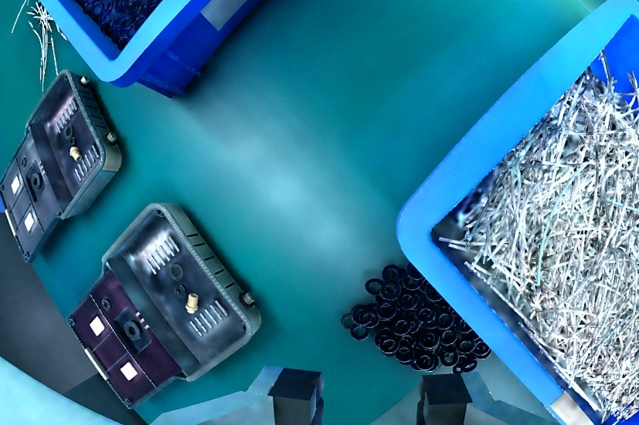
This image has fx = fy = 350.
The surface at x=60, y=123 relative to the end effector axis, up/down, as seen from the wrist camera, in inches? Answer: A correction of 4.3 in up.
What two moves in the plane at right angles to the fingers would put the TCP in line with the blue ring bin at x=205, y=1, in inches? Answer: Correction is 3.2 in to the left and 5.9 in up.
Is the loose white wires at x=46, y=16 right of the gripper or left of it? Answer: Left for the loose white wires at x=46, y=16.
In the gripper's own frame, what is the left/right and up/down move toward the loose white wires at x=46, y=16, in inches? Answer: To center the loose white wires at x=46, y=16 on the tool axis, the gripper moves 12.5 in to the left and 9.0 in up.
